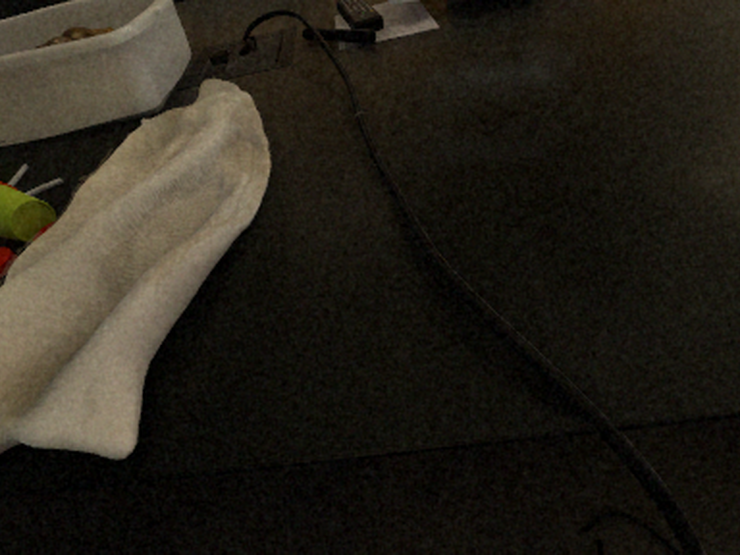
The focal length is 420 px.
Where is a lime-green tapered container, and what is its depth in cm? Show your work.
Location: (20, 224)
Opposite edges: (5, 236), (14, 189)
Span in pixels = √((14 - 5)² + (236 - 189)²) = 48 px
True span ≈ 4.1 cm
Depth = focal length · true span / span in pixels = 420 · 4.1 / 48 = 35.9 cm
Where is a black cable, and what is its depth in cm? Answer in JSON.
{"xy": [459, 286], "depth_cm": 21.5}
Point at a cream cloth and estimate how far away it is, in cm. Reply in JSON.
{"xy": [160, 216], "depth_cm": 29.8}
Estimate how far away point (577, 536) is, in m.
0.746
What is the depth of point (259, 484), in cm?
91.7
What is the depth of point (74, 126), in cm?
53.2
